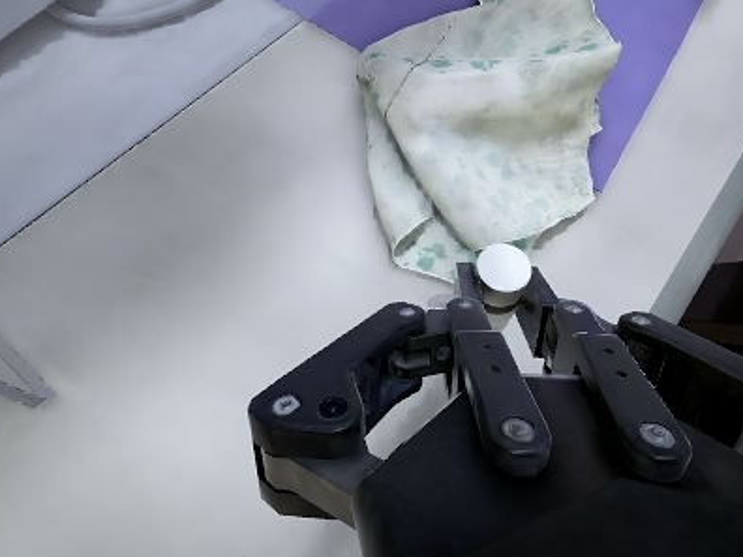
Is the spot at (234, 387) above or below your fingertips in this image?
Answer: below
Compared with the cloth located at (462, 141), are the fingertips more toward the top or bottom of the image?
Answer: bottom
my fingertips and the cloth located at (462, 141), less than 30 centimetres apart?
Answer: yep
